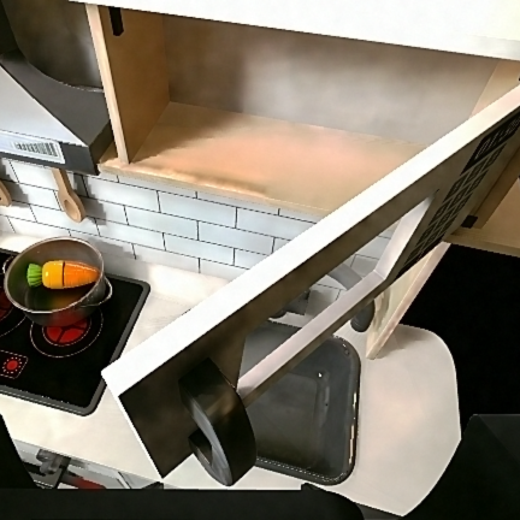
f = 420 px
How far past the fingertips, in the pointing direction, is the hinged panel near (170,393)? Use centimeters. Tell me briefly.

Around 0.5 cm forward.

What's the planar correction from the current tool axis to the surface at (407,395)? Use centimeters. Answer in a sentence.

It's 21.1 cm right and 20.6 cm down in the gripper's frame.

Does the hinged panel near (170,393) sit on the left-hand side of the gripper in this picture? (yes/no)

Yes.

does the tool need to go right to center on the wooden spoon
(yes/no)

No.

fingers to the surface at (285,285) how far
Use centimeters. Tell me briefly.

7.4 cm away.

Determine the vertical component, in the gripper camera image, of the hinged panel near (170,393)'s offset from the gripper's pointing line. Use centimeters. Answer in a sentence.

The hinged panel near (170,393) is 3.8 cm up.

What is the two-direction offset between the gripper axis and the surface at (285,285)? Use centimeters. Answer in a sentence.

The in-plane displacement from the gripper axis to the surface at (285,285) amounts to 1.8 cm right and 6.8 cm up.

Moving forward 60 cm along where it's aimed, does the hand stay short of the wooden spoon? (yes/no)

No.

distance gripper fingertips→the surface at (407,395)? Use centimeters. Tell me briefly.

42.8 cm in a straight line.

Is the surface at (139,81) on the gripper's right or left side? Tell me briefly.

Looks like left.

